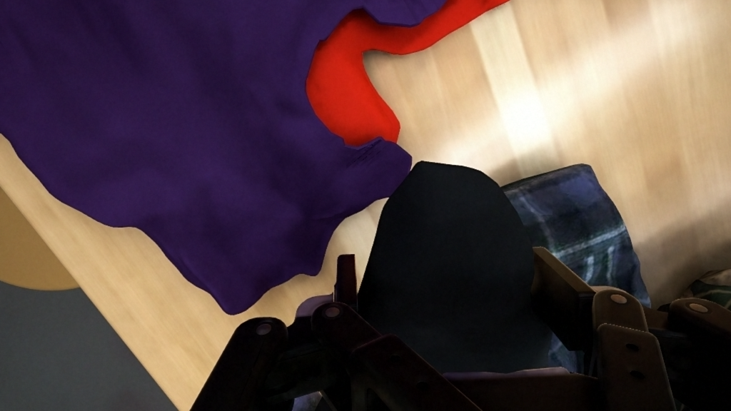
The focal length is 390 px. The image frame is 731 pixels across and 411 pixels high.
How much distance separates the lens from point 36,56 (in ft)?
0.651

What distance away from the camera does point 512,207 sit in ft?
0.435

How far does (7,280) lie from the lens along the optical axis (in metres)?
0.607

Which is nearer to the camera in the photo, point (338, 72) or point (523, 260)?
point (523, 260)

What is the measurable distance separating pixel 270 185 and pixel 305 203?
0.090 feet

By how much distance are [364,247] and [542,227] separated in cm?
11.5

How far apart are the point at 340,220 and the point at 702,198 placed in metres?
0.256

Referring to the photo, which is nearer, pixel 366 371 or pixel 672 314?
pixel 366 371

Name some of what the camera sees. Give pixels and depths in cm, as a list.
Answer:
- crumpled cloth [718,275]: 27.6 cm

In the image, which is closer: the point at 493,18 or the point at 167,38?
the point at 167,38

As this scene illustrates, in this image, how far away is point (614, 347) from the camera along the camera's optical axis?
0.283 ft

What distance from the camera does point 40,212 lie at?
0.833 feet

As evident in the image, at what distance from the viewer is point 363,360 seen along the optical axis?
0.281 ft

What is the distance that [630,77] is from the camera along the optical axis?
0.249 metres

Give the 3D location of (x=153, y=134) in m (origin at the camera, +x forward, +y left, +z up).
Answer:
(0.203, 0.110, 0.037)

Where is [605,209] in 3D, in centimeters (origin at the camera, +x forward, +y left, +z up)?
(22.4, -13.7, -0.2)

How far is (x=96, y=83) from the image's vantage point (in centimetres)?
20.2

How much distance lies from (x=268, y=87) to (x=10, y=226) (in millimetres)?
618
